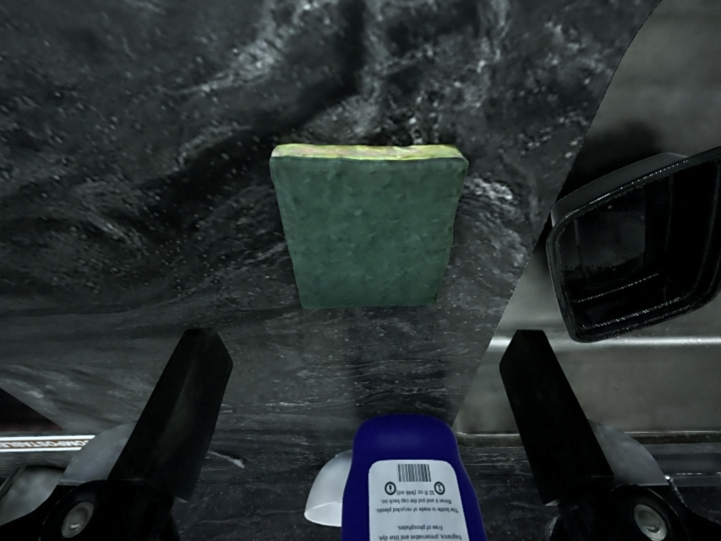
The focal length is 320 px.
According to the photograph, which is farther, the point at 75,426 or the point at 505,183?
the point at 75,426

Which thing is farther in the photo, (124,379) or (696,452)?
(696,452)

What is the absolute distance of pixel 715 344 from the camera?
43.0 centimetres

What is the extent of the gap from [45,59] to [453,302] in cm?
19.7

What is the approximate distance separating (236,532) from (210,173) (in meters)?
0.444

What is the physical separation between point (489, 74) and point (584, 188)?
0.236 m

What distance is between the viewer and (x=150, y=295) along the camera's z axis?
7.12 inches

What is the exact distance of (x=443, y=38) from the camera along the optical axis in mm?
101

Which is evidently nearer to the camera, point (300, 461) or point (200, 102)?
point (200, 102)

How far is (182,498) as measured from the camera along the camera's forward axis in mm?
74

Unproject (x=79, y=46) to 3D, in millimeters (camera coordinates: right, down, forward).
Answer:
(-90, -72, 104)

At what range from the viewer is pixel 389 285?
152 millimetres

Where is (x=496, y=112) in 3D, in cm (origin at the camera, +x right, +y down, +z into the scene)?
(5.1, -5.9, 11.6)

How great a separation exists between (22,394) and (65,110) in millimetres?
260

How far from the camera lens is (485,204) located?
14.2 centimetres

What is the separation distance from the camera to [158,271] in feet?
0.554

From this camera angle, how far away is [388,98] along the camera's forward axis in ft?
0.371
